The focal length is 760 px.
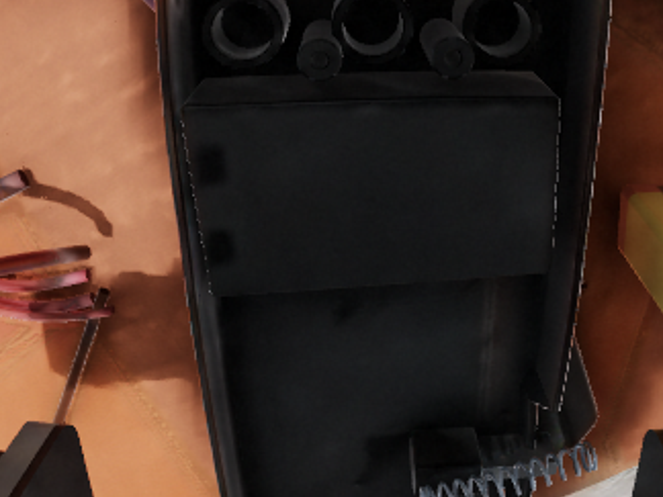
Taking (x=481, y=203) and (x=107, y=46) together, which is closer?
(x=481, y=203)

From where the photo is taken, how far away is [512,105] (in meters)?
0.112

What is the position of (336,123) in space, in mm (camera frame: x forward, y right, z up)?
(113, 1, 19)

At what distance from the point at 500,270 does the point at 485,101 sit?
30 millimetres

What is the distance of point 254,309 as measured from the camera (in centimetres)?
15.0

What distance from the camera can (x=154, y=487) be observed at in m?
0.194

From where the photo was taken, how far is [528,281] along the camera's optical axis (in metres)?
0.146

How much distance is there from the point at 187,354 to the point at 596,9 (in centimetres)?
11.6

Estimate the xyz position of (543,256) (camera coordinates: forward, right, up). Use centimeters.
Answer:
(12.4, 3.5, -0.2)

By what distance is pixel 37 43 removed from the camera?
0.140 metres

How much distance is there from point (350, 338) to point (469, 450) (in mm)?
36

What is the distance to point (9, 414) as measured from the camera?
184 mm

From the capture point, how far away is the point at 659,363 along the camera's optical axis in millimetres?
175

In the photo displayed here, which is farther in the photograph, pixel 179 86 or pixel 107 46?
pixel 107 46

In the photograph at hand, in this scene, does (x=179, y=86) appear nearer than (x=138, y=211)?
Yes

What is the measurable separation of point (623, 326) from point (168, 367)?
107 mm

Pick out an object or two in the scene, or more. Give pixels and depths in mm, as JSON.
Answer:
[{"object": "black meter case", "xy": [373, 336], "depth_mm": 152}, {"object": "metal spring", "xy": [426, 493], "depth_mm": 148}]

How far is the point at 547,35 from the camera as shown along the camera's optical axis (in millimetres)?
124
